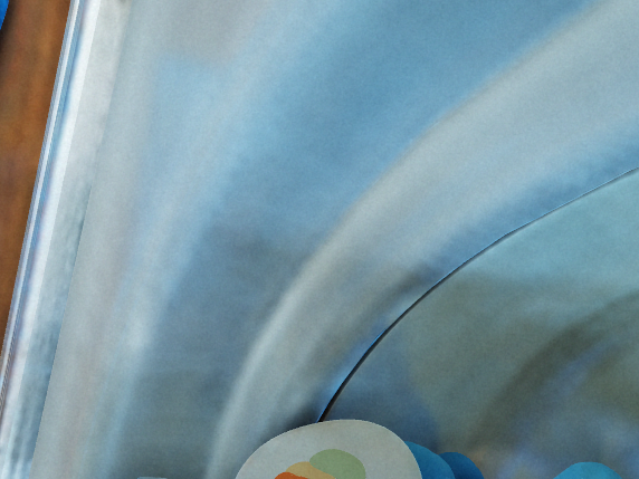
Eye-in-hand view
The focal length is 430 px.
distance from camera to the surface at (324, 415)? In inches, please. About 3.7 in
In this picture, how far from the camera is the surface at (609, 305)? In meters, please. About 0.119 m
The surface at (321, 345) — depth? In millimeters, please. About 80 mm
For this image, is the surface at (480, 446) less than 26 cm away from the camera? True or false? True
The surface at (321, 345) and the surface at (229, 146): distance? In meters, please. About 0.040 m
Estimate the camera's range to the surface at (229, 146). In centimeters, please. About 6.0 cm
